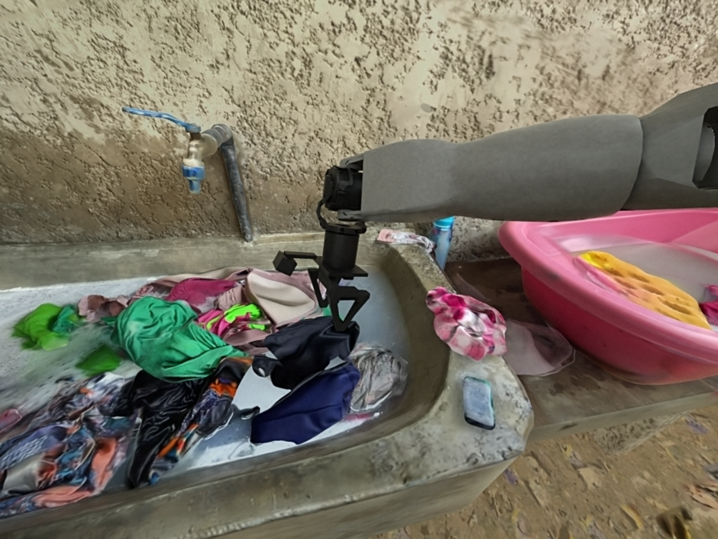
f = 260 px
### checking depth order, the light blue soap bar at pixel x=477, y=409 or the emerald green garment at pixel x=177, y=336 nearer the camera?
light blue soap bar

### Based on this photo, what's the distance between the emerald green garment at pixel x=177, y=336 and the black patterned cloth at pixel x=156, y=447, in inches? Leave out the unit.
5.7

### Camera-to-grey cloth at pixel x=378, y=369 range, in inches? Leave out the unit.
16.4

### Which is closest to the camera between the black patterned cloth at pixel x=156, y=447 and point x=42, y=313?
black patterned cloth at pixel x=156, y=447

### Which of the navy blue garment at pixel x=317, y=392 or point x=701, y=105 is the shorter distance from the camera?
point x=701, y=105

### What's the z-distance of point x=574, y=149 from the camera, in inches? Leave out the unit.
9.2

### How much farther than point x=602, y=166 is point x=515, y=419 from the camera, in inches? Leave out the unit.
3.3

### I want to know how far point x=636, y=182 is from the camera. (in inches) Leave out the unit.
9.0

